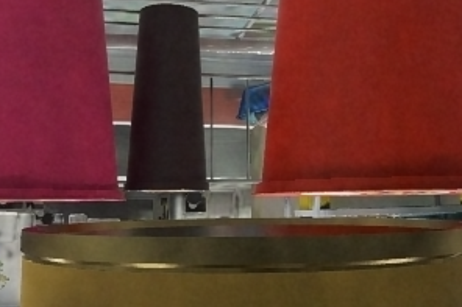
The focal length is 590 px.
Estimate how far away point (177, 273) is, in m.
0.066
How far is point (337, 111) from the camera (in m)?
0.213
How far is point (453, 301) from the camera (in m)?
0.074
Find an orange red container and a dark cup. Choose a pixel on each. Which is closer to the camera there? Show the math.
Orange red container: at (359, 53), depth ≈ 21.5 cm
Dark cup: at (180, 134), depth ≈ 33.9 cm
Comparison: 21.5 < 33.9
Answer: orange red container
